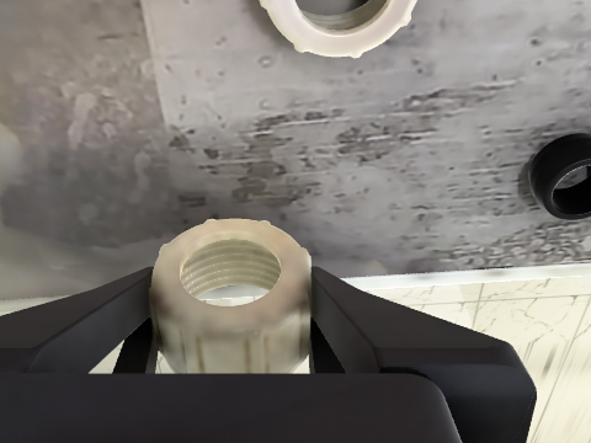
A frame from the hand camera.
1. Between the black rubber ring at (555, 155) and the spot at (424, 438), which is further from where the shot was taken?
the black rubber ring at (555, 155)
2. Which is nearest the camera out of the spot at (357, 401) and the spot at (353, 36)?
the spot at (357, 401)
3. Depth check: which is nearer the camera, the spot at (544, 171) or the spot at (429, 441)?
the spot at (429, 441)
4. At what distance from the camera does the spot at (565, 158) appear?
7.6 inches
